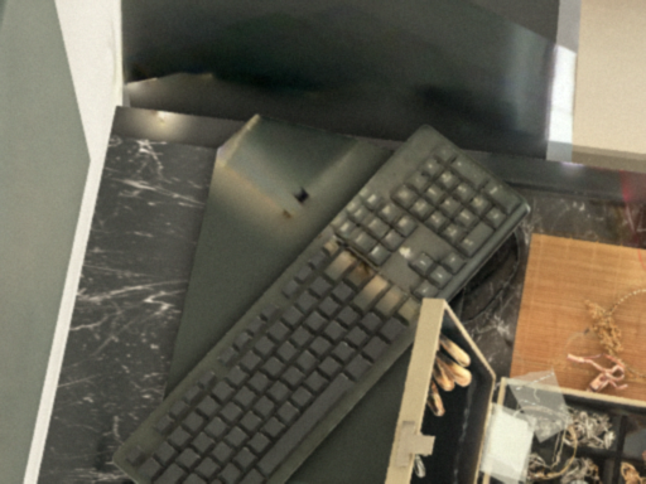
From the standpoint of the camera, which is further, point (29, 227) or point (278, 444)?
point (278, 444)

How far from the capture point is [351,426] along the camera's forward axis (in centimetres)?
230.5

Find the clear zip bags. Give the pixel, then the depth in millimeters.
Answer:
(543, 398), 2293 millimeters

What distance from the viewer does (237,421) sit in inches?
90.37

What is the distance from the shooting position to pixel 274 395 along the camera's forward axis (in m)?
2.30

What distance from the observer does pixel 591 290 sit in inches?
93.61

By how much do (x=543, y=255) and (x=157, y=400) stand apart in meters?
0.38

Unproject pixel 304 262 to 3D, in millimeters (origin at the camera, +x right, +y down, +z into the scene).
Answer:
(-17, 19, 2350)

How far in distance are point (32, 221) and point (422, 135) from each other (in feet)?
2.40

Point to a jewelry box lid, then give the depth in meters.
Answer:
(451, 439), 2.234 meters

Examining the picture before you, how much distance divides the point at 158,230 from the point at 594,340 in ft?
1.39

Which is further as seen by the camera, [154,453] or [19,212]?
[154,453]

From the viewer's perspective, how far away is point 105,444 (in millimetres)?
2335

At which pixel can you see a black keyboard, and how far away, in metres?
[308,329], 2.327 metres

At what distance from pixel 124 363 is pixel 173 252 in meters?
0.12

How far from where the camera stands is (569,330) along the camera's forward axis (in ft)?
7.75

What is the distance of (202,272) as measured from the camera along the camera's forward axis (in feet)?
7.77

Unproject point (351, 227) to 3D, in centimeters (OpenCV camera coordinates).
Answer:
(2.6, -1.3, 235.9)

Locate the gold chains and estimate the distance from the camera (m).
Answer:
(612, 324), 2.357 m

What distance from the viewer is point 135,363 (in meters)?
2.37
